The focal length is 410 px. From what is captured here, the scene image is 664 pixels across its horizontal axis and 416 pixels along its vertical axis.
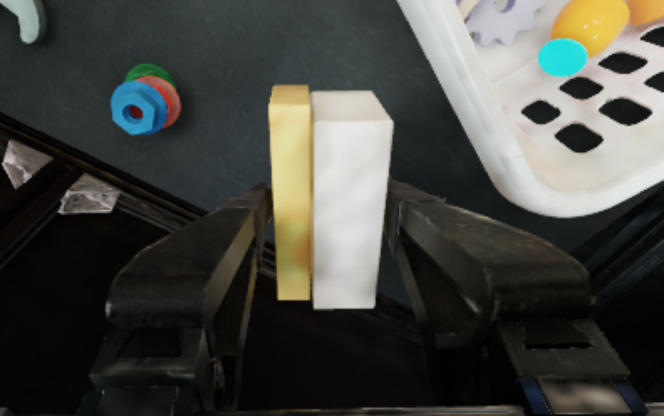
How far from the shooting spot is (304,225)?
0.438ft

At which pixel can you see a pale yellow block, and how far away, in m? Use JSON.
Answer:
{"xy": [290, 212], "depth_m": 0.131}

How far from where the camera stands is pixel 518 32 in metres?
0.270

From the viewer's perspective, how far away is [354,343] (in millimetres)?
340

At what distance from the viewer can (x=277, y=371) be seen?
0.267 meters

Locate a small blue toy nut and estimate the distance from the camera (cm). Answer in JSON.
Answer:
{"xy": [150, 119], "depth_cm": 23.8}

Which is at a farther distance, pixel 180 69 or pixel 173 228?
pixel 173 228

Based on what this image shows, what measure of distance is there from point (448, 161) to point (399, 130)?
1.87 inches

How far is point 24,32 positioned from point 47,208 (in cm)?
10.9

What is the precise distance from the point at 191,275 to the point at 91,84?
0.805ft

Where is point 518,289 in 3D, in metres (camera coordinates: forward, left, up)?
(0.082, -0.036, -0.016)

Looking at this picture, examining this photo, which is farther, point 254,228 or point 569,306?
point 254,228

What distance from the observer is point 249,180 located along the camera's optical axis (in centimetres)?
30.7

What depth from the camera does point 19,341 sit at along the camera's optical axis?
7.25 inches

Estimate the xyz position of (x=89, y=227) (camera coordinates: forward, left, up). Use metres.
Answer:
(0.266, 0.166, -0.013)

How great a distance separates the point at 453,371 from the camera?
0.114 metres

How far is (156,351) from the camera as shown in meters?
0.074

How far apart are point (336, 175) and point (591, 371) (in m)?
0.075

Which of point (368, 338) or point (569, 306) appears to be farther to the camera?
point (368, 338)
